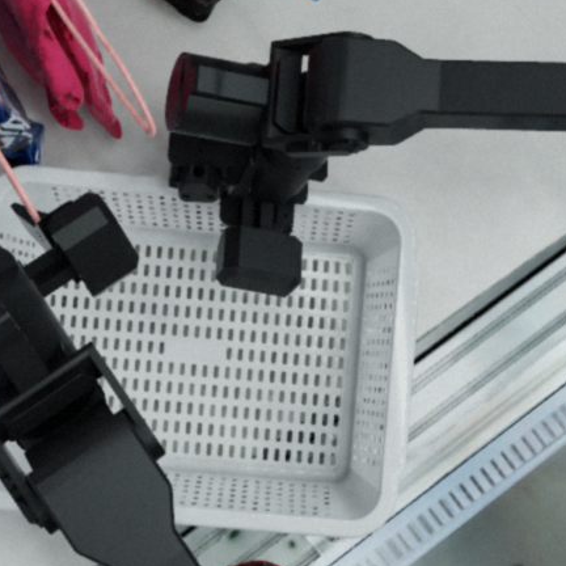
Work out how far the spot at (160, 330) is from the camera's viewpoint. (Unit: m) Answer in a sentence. The depth is 1.31 m.
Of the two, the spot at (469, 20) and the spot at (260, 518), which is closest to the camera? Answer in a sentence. That would be the spot at (260, 518).
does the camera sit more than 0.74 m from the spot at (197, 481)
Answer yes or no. Yes
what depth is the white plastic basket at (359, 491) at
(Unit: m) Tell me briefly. Somewhere near 1.25 m.
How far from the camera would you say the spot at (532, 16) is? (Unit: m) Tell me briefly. 1.40 m or so.
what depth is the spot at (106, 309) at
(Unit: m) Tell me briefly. Estimated at 1.33 m.
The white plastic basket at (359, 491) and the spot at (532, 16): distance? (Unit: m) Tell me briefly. ~0.47 m
